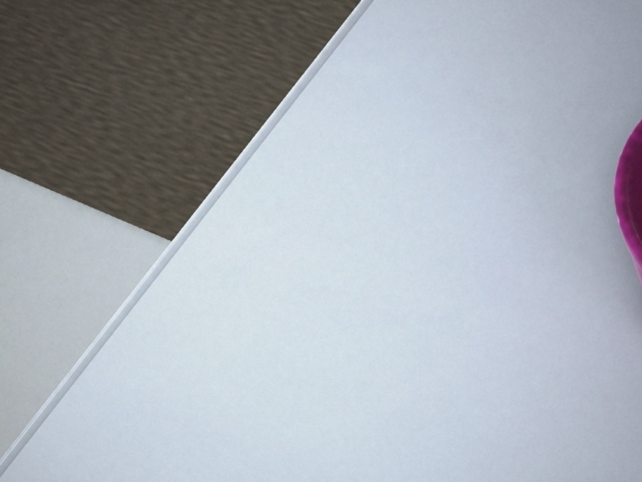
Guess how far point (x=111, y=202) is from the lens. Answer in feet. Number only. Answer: 6.7
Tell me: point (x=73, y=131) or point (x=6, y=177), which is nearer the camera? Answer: point (x=6, y=177)
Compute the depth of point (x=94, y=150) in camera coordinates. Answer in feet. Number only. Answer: 6.8
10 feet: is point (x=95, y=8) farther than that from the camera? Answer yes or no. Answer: No.
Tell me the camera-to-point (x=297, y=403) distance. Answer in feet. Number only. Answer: 1.9
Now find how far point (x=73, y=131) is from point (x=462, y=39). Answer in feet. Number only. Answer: 4.8
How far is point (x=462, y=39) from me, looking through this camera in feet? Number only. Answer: 2.0
